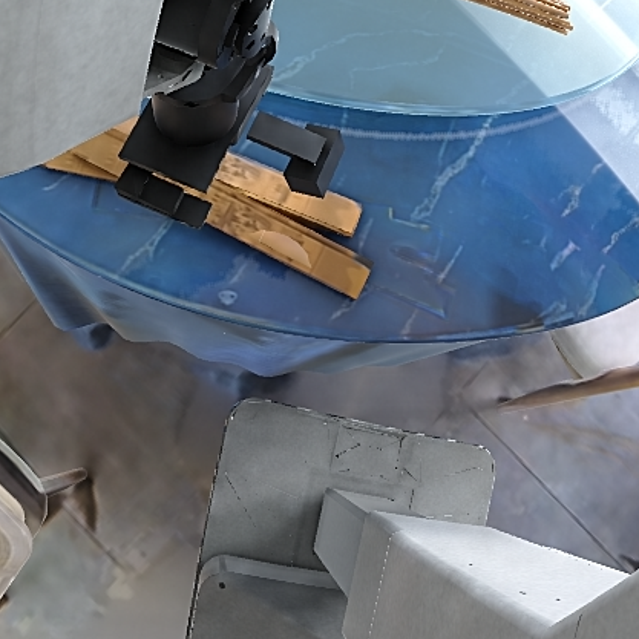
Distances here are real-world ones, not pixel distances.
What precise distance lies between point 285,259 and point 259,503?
577 mm

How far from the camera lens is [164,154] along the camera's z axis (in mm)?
354

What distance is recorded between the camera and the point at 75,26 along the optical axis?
0.557 feet

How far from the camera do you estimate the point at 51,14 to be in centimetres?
15.7

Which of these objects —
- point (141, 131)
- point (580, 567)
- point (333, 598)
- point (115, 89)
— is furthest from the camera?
point (333, 598)

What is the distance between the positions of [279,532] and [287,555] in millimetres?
43

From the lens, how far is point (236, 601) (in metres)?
0.77

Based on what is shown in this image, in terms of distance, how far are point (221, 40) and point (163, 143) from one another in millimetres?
134

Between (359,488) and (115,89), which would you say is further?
(359,488)

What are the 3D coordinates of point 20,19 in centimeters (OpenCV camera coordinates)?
(-9.9, -9.4, 14.9)

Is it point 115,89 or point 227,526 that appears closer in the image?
point 115,89

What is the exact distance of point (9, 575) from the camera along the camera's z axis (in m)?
0.51

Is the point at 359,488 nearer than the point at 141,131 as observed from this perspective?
No

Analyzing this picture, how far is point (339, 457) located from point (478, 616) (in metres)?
0.67

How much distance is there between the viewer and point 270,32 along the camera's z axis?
0.887ft

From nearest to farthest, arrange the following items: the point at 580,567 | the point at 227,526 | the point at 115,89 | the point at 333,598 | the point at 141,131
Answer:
the point at 115,89, the point at 141,131, the point at 580,567, the point at 333,598, the point at 227,526

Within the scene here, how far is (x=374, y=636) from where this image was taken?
0.46m

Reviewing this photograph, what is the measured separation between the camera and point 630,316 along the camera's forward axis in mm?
910

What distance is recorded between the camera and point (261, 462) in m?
0.94

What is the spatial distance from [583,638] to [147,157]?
0.36m

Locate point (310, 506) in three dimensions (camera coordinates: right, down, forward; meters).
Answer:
(-0.020, 0.318, 0.943)

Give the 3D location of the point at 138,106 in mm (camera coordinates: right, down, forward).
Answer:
(-83, -94, 236)

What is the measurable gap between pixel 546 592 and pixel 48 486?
2.642ft
